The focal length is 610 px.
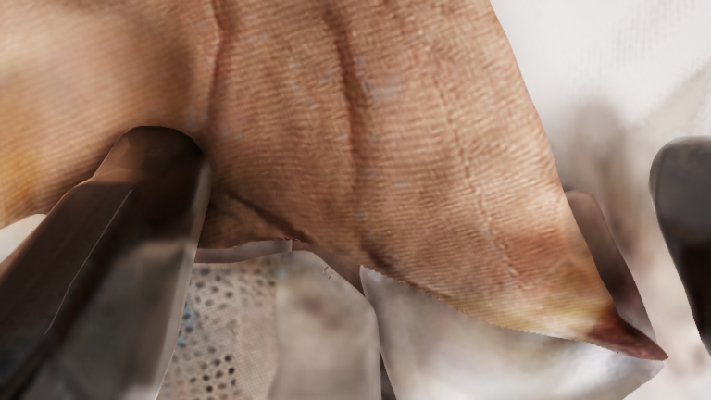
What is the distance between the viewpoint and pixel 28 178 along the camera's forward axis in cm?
10.0

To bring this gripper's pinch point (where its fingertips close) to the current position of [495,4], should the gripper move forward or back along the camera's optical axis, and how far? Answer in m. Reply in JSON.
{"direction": "forward", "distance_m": 0.025}

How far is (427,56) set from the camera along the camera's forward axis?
3.25 inches

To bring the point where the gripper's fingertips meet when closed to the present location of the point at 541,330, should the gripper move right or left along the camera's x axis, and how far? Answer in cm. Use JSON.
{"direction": "right", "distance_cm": 2.1}

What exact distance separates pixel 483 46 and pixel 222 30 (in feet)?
0.123

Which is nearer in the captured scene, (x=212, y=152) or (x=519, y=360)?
(x=212, y=152)

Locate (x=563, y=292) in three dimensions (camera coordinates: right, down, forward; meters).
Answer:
(0.035, 0.015, 0.103)

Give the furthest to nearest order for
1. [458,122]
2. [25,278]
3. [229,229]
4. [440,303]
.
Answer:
[440,303] > [229,229] > [458,122] > [25,278]

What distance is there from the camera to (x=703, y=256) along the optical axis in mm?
87

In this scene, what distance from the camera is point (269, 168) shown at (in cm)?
9.9

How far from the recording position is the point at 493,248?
96 millimetres

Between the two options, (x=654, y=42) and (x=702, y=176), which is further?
(x=654, y=42)

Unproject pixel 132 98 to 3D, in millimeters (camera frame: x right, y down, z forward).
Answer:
(-35, -16, 97)

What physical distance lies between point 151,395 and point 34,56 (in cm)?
5.1

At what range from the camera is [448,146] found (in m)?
0.085

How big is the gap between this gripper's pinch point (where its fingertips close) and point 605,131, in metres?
0.043

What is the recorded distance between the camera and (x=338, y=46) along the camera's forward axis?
8.6 centimetres

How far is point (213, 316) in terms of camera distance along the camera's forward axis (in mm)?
120

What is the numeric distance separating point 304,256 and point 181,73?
42 millimetres

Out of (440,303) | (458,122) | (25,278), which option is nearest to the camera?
(25,278)

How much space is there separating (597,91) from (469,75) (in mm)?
55

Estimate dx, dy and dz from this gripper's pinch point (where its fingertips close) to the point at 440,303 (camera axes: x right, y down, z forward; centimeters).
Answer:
(0.5, 2.8, 1.9)

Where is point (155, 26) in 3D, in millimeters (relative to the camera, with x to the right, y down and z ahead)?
(-30, -26, 91)

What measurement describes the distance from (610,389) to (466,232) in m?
0.055

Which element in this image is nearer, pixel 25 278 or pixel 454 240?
pixel 25 278

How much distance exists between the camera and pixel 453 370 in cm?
12.6

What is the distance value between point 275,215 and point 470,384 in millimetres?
56
